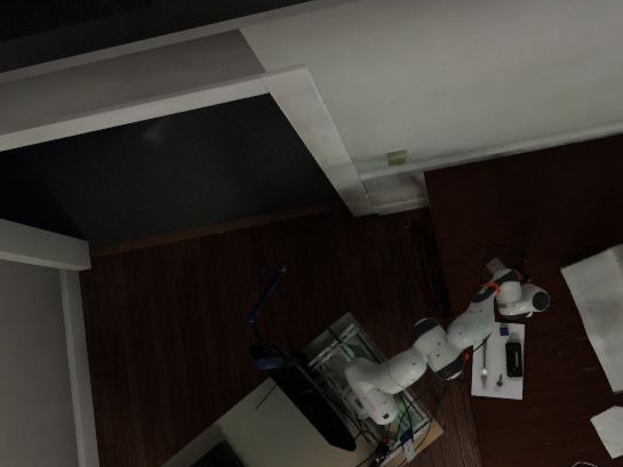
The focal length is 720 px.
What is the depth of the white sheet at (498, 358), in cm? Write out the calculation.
Actual size: about 30.1 cm
Endpoints: (496, 397), (500, 321)
Size in the image = sqrt((500 - 496)^2 + (397 - 321)^2) = 76 px
Distance from the camera = focal length * actual size / size in the image = 720 * 30.1 / 76 = 285.2 cm
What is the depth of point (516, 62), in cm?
198.4
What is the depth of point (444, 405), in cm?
367.2
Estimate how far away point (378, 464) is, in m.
2.922
